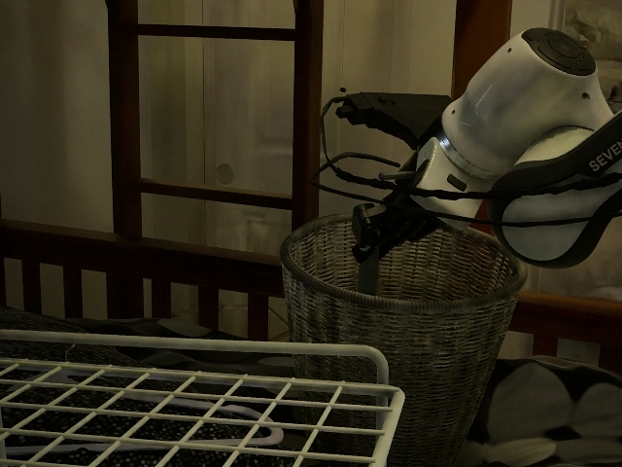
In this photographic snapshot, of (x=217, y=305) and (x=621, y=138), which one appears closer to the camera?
(x=621, y=138)

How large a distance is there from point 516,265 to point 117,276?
2.843 feet

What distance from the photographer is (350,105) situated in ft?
2.769

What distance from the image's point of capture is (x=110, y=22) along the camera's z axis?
1.509 m

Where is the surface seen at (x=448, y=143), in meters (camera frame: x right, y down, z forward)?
(0.133, -0.087, 0.791)

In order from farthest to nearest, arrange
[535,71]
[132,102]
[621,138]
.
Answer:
1. [132,102]
2. [535,71]
3. [621,138]

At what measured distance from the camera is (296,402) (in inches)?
14.98

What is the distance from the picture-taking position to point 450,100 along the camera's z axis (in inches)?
36.05

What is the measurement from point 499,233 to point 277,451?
431mm

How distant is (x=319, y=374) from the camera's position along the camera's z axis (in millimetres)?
929

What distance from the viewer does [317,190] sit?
4.783 feet

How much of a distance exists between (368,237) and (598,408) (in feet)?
1.414

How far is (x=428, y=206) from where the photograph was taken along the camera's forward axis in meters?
0.782

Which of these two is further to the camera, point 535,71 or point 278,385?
point 535,71

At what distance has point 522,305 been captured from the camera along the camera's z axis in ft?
4.051

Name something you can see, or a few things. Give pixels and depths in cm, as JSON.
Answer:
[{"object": "wire shelf", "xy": [384, 427], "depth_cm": 35.2}, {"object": "wicker basket", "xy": [456, 409], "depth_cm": 92.5}]

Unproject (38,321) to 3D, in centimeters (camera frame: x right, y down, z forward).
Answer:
(-36.5, 11.8, 110.8)

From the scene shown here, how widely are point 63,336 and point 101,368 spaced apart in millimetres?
31
